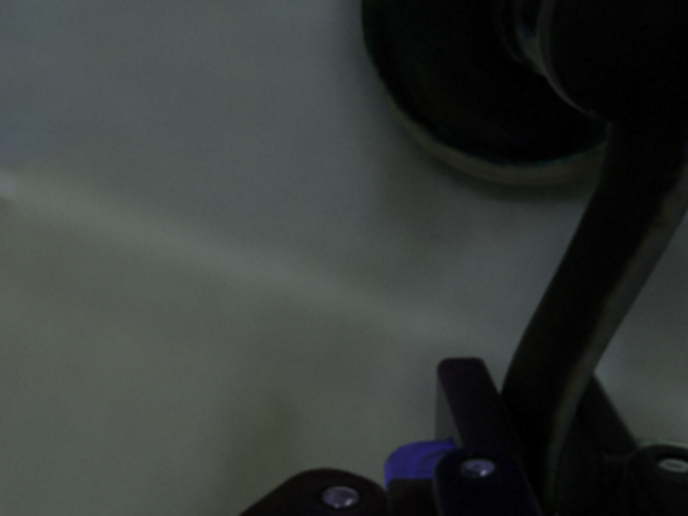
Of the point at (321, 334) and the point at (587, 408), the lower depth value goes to the point at (587, 408).
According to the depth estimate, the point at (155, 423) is 195 millimeters from the camera.
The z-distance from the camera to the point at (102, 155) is 177 millimeters.
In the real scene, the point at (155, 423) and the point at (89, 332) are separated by 23 millimeters, point to point.
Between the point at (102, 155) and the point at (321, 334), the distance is 55 millimeters.
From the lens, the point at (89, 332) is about 188 millimeters away.
